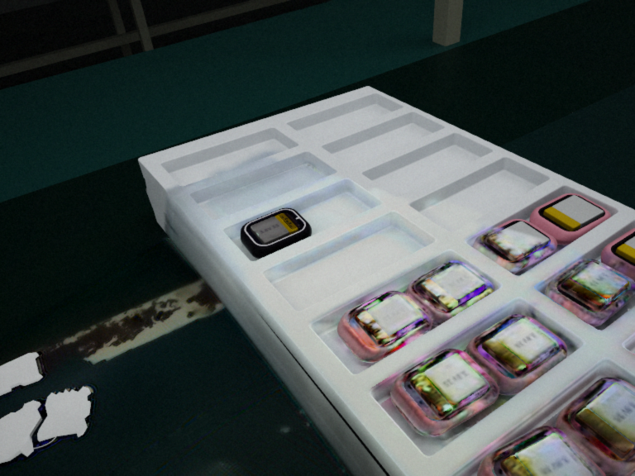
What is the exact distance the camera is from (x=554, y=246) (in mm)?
370

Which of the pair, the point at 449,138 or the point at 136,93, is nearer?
the point at 449,138

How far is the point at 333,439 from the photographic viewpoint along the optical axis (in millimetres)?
333

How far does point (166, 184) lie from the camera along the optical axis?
46.4cm

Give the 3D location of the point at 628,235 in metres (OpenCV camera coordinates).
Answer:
(0.215, -0.001, 0.372)

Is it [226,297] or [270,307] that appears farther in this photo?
[226,297]

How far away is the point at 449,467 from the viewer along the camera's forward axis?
0.255m

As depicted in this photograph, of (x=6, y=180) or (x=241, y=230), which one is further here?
(x=6, y=180)

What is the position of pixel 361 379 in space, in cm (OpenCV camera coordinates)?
(2.4, 7.8, 29.6)

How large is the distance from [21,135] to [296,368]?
23.04 inches

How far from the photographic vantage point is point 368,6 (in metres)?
1.030

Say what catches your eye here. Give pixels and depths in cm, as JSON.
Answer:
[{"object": "pink casing", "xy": [512, 340], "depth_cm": 31.0}]

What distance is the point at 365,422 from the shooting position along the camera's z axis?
27.6 cm

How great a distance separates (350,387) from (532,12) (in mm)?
871

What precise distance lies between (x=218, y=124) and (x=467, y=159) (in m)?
0.352

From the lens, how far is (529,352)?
302 mm

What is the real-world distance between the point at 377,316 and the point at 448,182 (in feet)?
0.507

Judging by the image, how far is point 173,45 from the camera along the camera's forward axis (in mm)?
945
